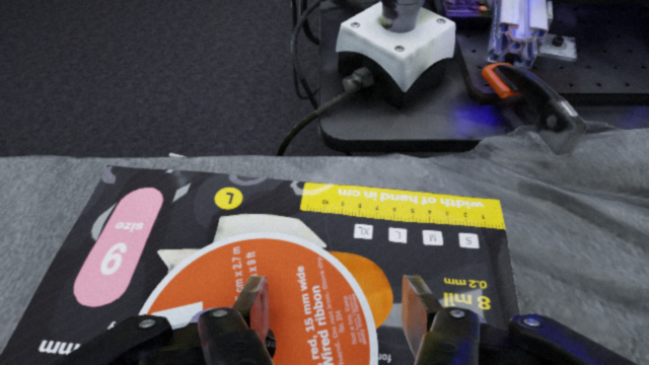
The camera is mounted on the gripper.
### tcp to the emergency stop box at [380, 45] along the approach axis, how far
0.186 meters.

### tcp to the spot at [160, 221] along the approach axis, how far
0.068 meters.

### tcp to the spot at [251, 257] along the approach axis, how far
0.019 meters.

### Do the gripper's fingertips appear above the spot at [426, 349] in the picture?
Yes.

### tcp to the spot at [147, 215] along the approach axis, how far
0.073 meters.

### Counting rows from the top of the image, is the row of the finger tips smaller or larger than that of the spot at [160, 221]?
The row number is larger for the finger tips.

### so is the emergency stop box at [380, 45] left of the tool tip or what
no

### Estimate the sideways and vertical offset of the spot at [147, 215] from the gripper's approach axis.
It's 0.105 meters left and 0.021 meters up.

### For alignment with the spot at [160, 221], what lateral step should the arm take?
Something like 0.096 meters left.

